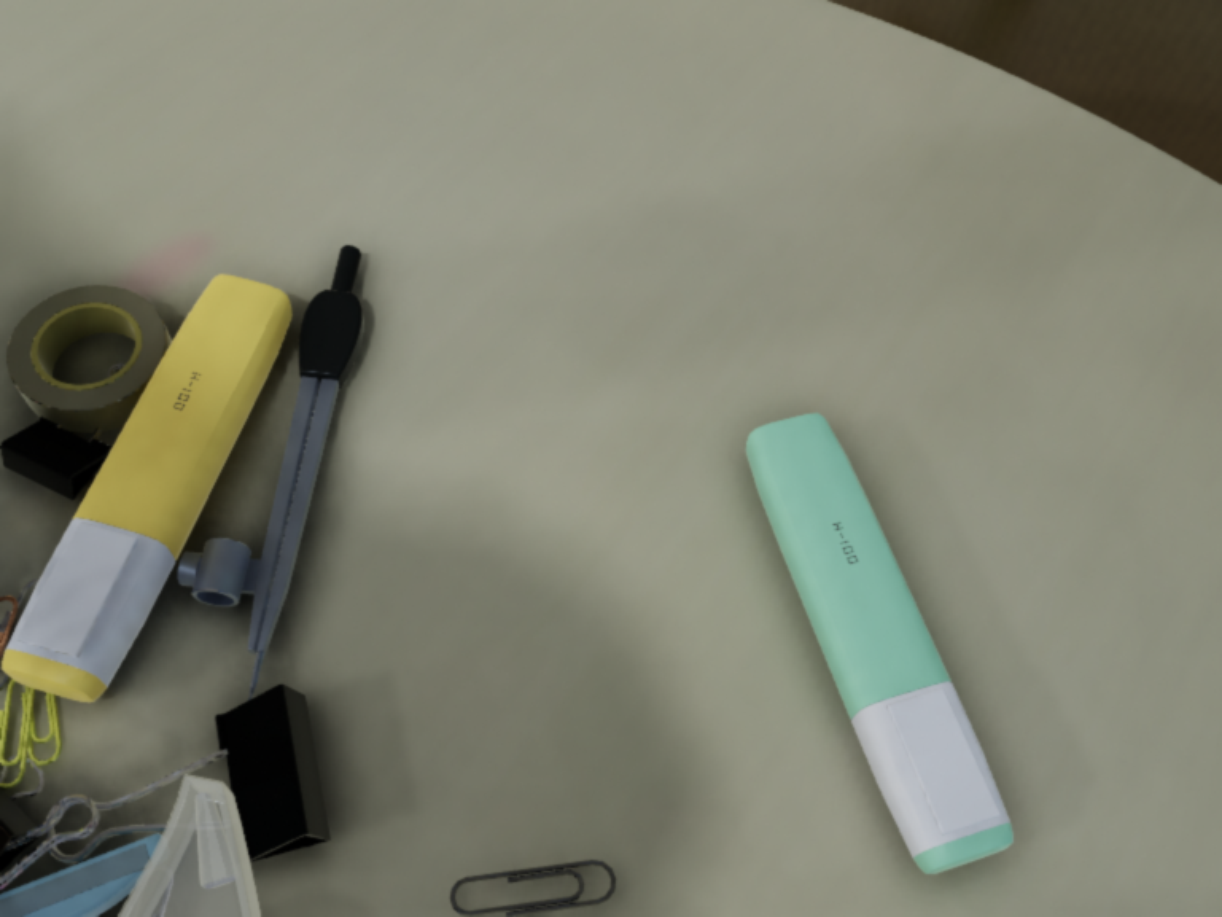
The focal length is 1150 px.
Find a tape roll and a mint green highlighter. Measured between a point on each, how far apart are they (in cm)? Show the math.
Tape roll: pixel (139, 320), depth ≈ 29.1 cm
Mint green highlighter: pixel (856, 632), depth ≈ 26.4 cm
Gap in the image plane ≈ 19.1 cm
Depth gap = 29.1 - 26.4 = 2.7 cm
Straight-line distance = √(gap in the image plane² + depth gap²) = √(19.1² + 2.7²) = 19.3 cm
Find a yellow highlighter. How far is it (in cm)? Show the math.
Location: (172, 462)
Opposite edges: (145, 388), (238, 434)
Apparent size = √((238 - 145)² + (434 - 388)²) = 104 px
Physical size ≈ 2.4 cm
Distance from the camera = focal length · physical size / apparent size = 1150 · 2.4 / 104 = 26.5 cm
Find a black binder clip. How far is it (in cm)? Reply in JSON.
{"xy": [291, 798], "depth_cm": 23.9}
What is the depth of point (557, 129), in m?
0.351
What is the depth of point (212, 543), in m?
0.265
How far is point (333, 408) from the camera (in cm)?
29.4
